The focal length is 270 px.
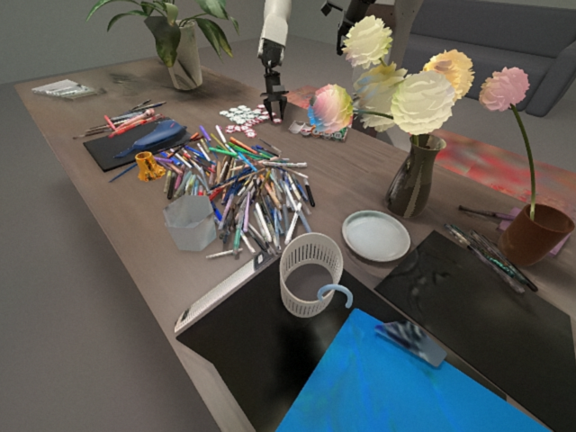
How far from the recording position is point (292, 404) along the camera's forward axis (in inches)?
15.77

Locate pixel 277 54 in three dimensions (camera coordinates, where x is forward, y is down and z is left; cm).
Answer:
(97.3, -58.2, 3.8)

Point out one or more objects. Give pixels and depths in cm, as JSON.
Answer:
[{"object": "black notebook", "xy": [105, 161], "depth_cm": 85.8}, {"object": "pot plant", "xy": [175, 47], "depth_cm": 110.8}, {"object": "clear plastic chip tray", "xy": [293, 130], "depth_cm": 100.2}, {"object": "white slotted basket", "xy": [301, 283], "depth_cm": 54.7}, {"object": "black rectangular panel", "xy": [276, 342], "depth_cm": 46.5}, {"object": "black folder", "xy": [520, 352], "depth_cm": 45.0}]

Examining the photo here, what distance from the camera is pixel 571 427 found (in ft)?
1.238

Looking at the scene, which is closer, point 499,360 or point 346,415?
point 346,415

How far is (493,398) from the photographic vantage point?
39.7 cm

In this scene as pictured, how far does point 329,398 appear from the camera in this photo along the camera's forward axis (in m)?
0.398

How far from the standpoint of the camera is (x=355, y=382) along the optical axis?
41.3 cm

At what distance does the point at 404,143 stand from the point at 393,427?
160.3 centimetres

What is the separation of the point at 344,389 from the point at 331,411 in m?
0.036

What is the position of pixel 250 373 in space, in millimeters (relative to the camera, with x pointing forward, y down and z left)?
(430, 252, 60)

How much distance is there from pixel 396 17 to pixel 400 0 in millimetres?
56

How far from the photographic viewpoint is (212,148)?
36.02 inches

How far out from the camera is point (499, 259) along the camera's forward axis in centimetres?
58.7

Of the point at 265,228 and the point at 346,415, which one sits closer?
the point at 346,415

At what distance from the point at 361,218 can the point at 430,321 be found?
278mm

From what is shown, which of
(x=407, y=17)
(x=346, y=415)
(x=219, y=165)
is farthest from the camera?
(x=407, y=17)

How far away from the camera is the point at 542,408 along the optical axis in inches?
15.50
